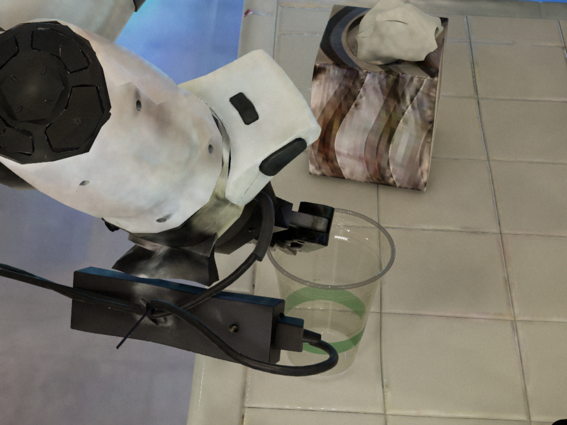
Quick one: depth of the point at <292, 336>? 66 cm
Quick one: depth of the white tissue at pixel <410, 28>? 100 cm
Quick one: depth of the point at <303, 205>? 76 cm
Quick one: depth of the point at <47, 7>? 60 cm
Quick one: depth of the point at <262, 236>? 67 cm
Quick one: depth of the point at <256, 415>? 89 cm
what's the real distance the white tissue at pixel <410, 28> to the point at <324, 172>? 18 cm
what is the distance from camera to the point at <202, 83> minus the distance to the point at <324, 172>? -45 cm
